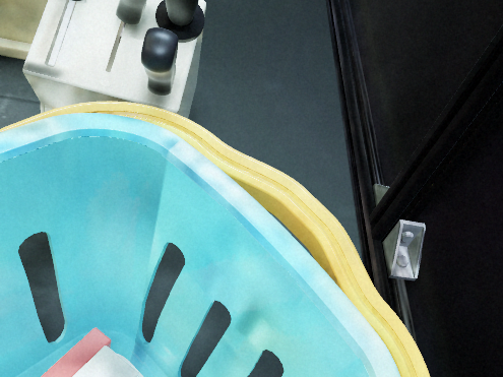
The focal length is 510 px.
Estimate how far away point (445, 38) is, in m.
0.36
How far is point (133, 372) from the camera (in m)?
0.23
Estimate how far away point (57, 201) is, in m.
0.21
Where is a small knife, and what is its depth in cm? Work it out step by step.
Location: (159, 71)
Edges: (141, 61), (175, 61)
Size in the image = 175 − 141 = 34 px
True size ≈ 1.3 cm
Distance from the camera = focal length × true size / size in the image = 510 × 1.3 / 34 = 19.5 cm
